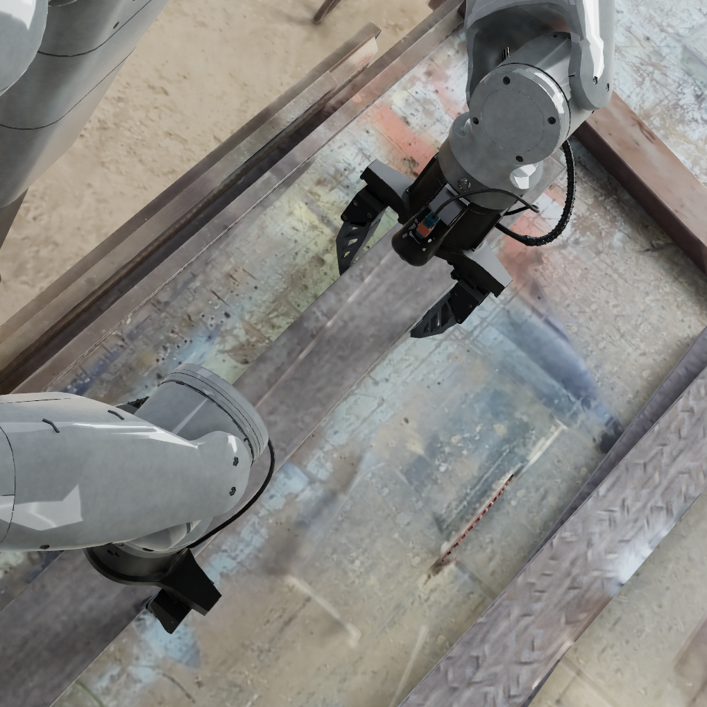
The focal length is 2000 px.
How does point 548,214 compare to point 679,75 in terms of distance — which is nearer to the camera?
point 548,214

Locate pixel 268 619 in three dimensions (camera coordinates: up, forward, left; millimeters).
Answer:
(-208, 1563, 66)

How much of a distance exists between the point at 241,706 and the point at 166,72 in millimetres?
1384

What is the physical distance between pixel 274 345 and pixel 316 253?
15.9cm

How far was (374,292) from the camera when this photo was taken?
5.548ft

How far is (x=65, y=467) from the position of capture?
1122 millimetres

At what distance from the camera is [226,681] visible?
1.523 m

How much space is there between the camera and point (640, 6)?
208.3 cm

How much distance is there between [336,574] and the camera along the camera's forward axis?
1607 millimetres

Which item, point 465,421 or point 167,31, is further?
point 167,31

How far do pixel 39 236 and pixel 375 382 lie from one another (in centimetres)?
92.1

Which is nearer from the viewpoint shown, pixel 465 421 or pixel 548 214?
pixel 465 421

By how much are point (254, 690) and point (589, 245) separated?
0.591 m

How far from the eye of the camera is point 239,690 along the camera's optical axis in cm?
152.4

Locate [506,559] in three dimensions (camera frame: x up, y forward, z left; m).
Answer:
(-0.173, 1.678, -0.128)

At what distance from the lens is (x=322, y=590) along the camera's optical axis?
1.595 metres

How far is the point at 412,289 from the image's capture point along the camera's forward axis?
1.708 metres
